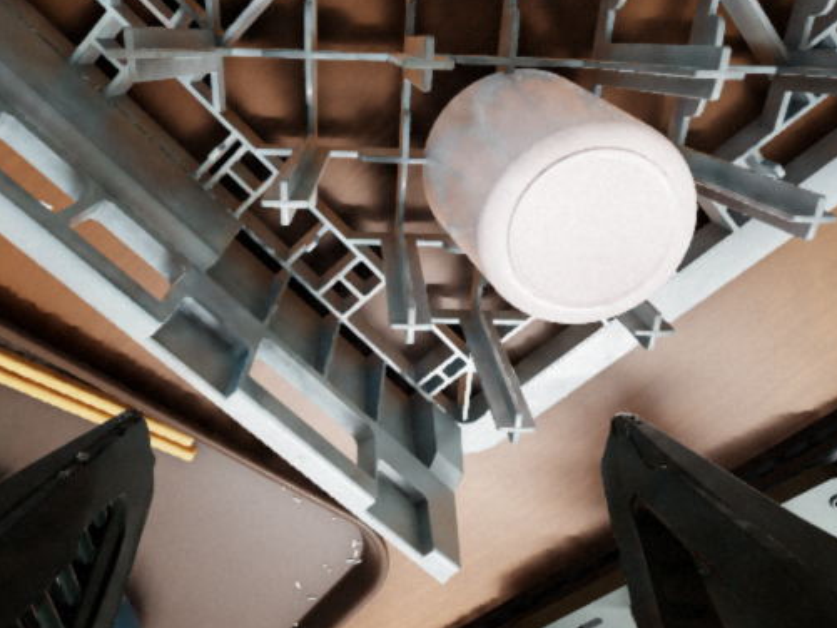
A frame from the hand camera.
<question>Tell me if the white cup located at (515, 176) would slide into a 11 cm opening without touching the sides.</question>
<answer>Yes</answer>
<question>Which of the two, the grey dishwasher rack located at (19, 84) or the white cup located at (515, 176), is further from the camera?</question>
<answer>The grey dishwasher rack</answer>
